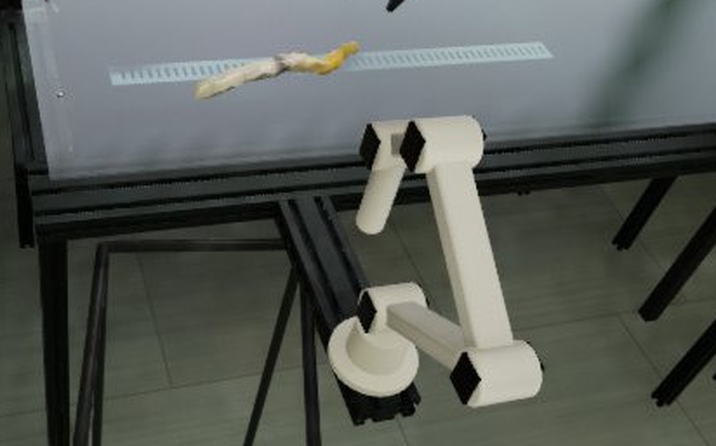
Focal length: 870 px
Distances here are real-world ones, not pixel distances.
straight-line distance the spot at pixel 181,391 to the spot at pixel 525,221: 3 feet
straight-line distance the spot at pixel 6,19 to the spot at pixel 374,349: 2 feet
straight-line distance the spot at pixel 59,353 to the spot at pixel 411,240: 4 feet
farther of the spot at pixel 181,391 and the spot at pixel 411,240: the spot at pixel 411,240
